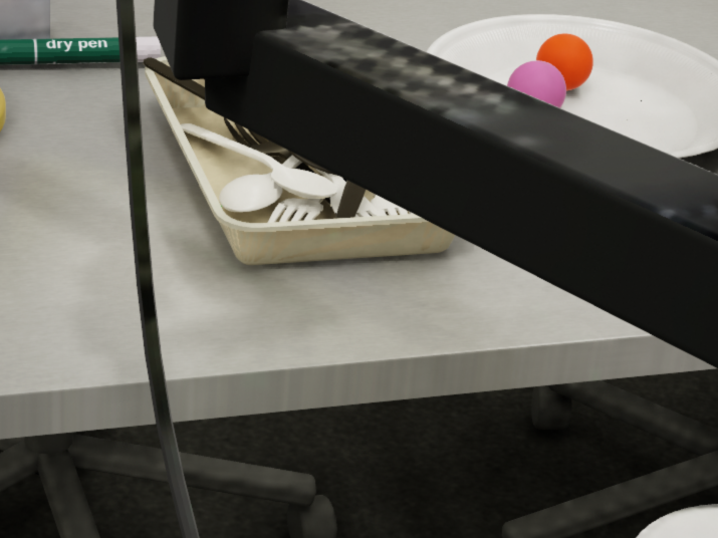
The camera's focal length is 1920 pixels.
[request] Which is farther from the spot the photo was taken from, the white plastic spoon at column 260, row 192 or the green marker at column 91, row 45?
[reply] green marker
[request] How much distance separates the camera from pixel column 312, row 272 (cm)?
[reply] 109
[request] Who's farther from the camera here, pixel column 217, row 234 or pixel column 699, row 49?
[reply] pixel column 699, row 49
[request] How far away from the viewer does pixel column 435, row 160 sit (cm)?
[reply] 47
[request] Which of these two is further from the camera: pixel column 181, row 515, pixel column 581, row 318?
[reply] pixel column 581, row 318
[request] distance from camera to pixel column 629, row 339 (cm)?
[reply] 106
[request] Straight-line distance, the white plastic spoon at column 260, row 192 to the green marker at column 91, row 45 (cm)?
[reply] 24
